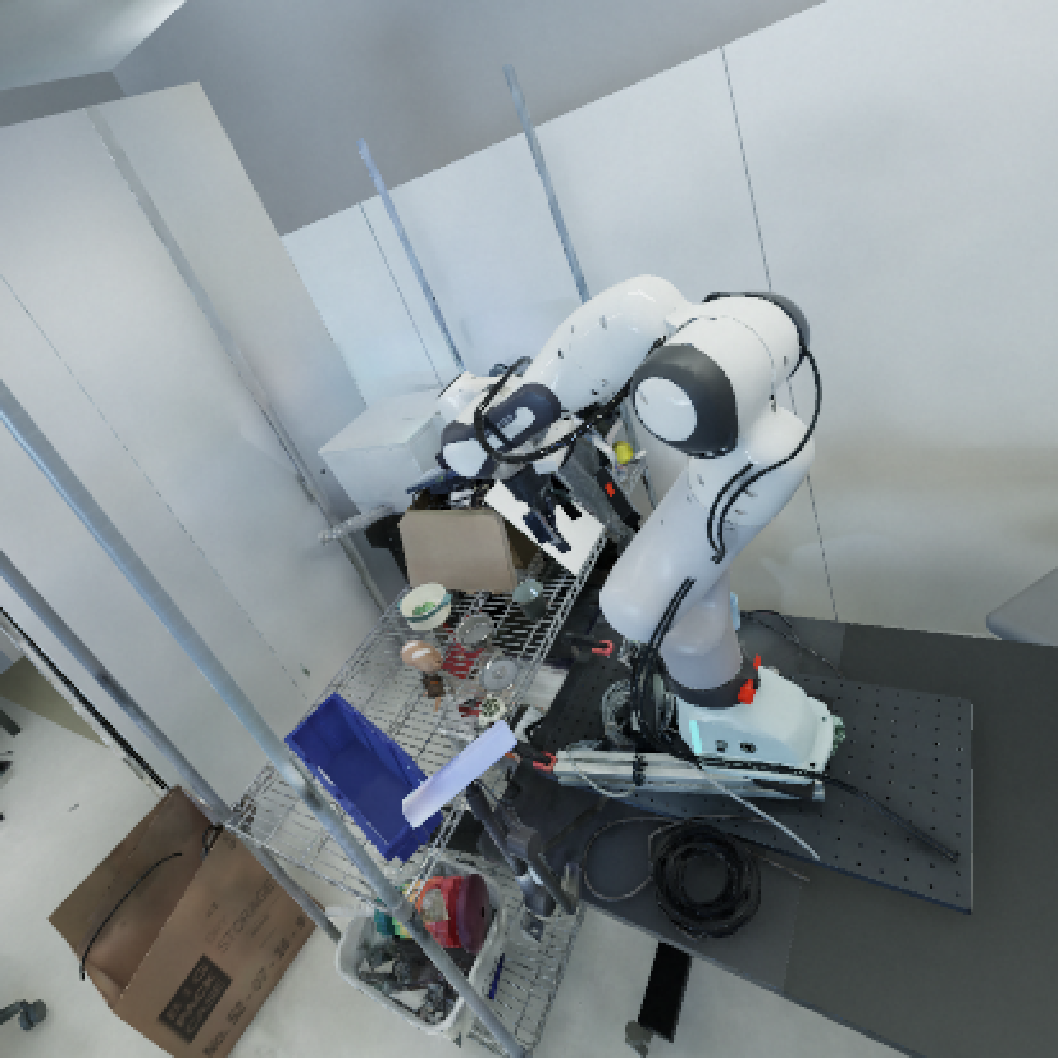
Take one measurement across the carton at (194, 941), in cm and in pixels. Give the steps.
Physical span ≈ 58.0 cm
Edge pixels: (105, 856), (261, 1006)
Apparent span = √((261 - 105)² + (1006 - 856)²) = 216 px
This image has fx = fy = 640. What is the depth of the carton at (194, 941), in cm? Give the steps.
Depth = focal length · physical span / apparent span = 640 · 58.0 / 216 = 171.9 cm
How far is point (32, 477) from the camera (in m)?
1.690
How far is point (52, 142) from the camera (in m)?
1.749
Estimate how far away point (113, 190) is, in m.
1.867
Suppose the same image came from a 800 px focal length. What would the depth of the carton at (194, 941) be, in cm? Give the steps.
Depth = focal length · physical span / apparent span = 800 · 58.0 / 216 = 214.8 cm
